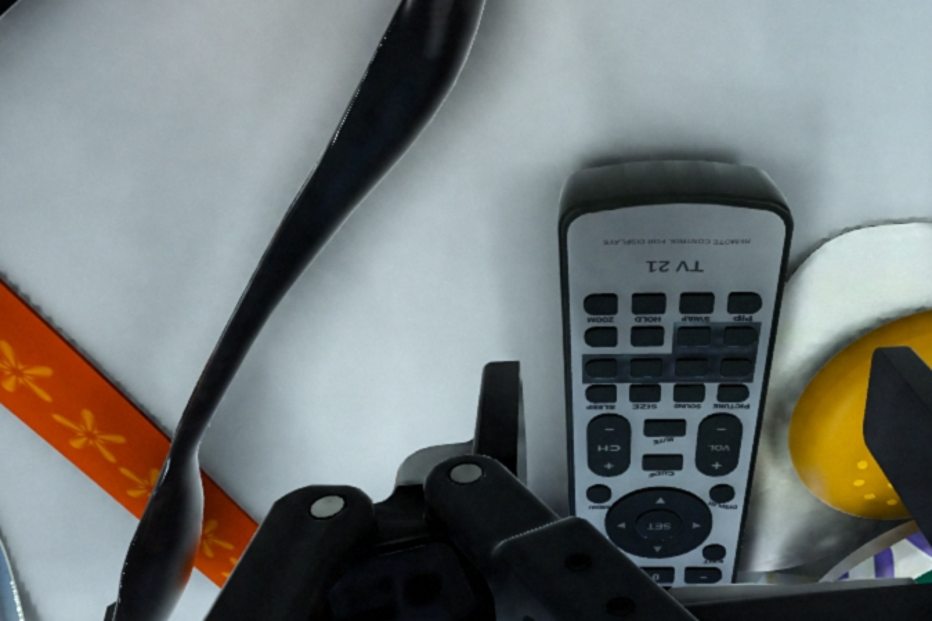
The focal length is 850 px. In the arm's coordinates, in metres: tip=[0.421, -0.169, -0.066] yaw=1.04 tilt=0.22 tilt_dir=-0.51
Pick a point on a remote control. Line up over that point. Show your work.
Remote control: at (643, 316)
Going straight down, the gripper lands at: (676, 320)
Offset right in the image ≈ -0.008 m
Offset up in the image ≈ 0.001 m
Image right, in the arm's axes = (cos(yaw), sin(yaw)) = (cos(1.04), sin(1.04)) = (0.506, 0.862)
Image up, in the arm's axes = (-sin(yaw), cos(yaw)) = (-0.862, 0.506)
Move = offset right × image right + offset up × image up = -0.008 × (0.506, 0.862) + 0.001 × (-0.862, 0.506) = (-0.005, -0.006) m
Target = tip + move = (0.421, -0.169) + (-0.005, -0.006) = (0.416, -0.175) m
Distance to move = √((-0.005)² + (-0.006)²) = 0.008 m
Lined up before moving (within 0.02 m)? 0.008 < 0.02, so yes
